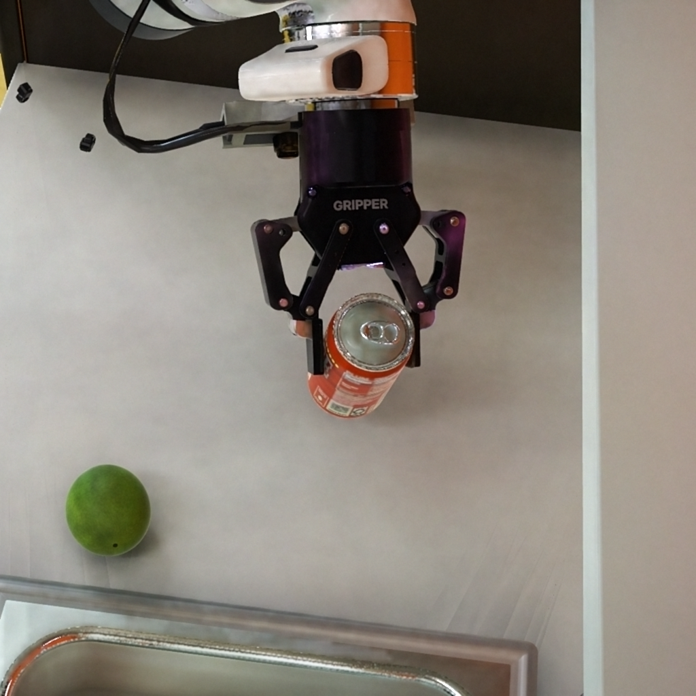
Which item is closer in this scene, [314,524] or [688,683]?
[688,683]

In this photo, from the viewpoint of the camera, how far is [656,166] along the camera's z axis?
55.5cm

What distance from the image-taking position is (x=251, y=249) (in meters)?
1.23

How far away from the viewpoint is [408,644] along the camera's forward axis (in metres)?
1.00

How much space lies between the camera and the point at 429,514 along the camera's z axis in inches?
42.05

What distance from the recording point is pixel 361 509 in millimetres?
1067

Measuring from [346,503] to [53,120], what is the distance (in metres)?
0.46

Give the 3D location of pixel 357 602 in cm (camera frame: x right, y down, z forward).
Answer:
(0.7, 17.0, 101.8)

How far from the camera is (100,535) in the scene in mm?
991

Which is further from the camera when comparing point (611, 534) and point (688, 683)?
point (611, 534)

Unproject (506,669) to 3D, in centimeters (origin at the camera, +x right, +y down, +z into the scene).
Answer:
(10.3, 20.8, 99.0)

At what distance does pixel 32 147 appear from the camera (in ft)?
4.23

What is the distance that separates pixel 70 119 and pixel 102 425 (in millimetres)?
335

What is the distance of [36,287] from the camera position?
1.19m

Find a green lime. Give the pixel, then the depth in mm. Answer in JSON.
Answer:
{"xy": [113, 492], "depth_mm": 995}

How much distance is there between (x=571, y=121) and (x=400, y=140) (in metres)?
0.40

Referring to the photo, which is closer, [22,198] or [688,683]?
[688,683]

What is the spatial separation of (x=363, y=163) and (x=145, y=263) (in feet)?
1.00

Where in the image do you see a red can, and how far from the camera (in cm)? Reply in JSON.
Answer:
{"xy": [362, 347], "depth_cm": 97.5}
